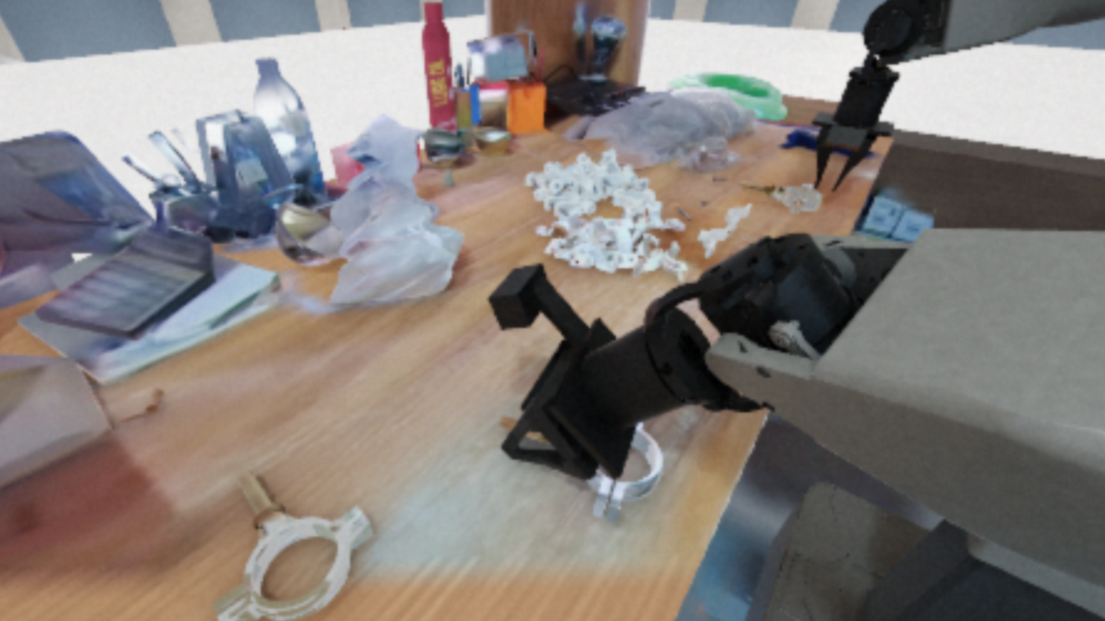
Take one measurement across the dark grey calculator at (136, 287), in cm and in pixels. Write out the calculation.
Real span ≈ 16.6 cm
Opposite edges: (79, 330), (208, 236)
Span in pixels = sqrt((208 - 79)^2 + (330 - 236)^2) = 160 px
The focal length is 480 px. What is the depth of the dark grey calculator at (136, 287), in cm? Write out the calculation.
Distance from the camera = focal length * real span / span in pixels = 480 * 16.6 / 160 = 49.8 cm
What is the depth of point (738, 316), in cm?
23.4
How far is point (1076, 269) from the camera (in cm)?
16.4
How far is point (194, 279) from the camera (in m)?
0.52
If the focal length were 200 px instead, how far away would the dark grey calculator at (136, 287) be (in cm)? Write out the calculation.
Distance from the camera = focal length * real span / span in pixels = 200 * 16.6 / 160 = 20.8 cm
